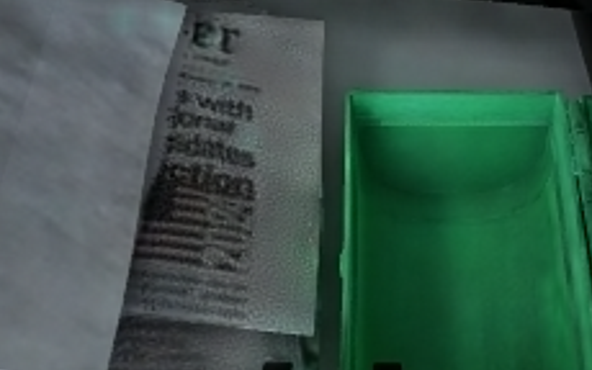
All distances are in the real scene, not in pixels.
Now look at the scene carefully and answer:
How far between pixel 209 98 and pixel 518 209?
0.379ft

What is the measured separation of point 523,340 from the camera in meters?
0.220

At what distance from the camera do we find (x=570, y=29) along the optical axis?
0.357 meters

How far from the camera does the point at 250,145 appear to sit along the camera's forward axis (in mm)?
237

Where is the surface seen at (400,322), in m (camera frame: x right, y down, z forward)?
(0.035, 0.047, 0.230)

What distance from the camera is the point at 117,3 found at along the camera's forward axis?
244mm

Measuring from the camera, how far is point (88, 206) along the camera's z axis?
0.650ft

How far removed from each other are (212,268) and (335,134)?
8.6 cm

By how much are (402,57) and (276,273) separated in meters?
0.135

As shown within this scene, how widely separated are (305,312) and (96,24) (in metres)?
0.112

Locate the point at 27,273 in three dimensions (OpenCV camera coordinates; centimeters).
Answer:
(-6.6, 2.3, 18.1)

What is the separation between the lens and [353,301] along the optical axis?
212mm

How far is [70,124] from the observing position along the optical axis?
211 mm

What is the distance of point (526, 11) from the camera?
1.159 feet

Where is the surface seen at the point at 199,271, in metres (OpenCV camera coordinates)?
(-0.027, 0.026, 0.208)

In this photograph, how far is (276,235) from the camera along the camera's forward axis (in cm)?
22.1
